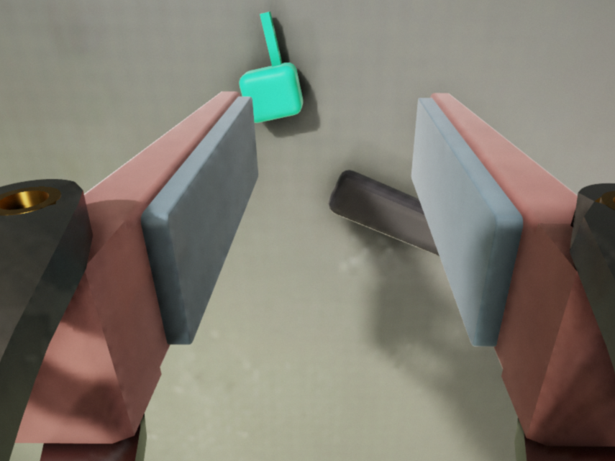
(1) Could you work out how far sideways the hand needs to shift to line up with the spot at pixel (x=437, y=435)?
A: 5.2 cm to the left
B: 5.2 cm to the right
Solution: B
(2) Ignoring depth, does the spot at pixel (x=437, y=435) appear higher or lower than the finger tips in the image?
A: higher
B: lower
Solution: B
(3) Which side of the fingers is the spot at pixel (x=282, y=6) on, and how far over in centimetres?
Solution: 1.7 cm to the left
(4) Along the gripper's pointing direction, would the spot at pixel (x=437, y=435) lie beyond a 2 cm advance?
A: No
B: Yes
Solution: B
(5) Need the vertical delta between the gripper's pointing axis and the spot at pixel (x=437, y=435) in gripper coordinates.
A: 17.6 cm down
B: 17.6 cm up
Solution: A
